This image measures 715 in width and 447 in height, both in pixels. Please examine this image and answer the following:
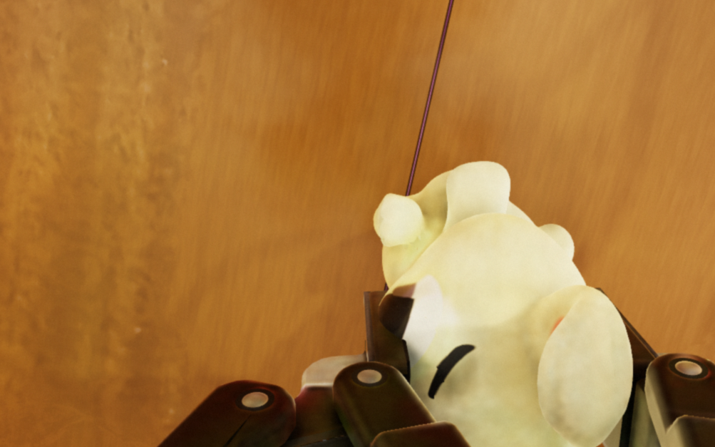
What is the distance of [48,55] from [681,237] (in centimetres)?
21.9

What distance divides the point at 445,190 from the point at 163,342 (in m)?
0.13

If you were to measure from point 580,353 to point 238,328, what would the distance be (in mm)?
185

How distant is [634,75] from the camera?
24.5cm

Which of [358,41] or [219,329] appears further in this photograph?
[219,329]

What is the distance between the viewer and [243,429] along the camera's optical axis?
0.11 m

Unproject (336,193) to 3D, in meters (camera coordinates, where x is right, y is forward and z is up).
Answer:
(-0.007, 0.252, 0.010)

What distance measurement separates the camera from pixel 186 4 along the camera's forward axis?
233 mm

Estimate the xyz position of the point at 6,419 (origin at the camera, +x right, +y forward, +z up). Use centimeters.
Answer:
(-12.5, 26.9, -7.0)

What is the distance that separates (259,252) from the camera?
25.6 centimetres

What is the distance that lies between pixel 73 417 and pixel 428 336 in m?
0.18

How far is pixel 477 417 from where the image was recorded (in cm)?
13.1

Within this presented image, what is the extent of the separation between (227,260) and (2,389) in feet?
0.31

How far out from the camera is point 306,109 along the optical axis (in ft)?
0.80

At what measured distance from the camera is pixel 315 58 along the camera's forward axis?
0.24 meters

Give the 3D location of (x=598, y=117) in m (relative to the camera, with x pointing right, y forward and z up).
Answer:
(0.080, 0.249, 0.035)

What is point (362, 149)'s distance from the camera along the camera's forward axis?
24.8 centimetres

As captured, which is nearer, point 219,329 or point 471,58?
point 471,58

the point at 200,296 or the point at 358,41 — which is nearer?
the point at 358,41

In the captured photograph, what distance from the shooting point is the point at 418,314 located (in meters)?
0.14
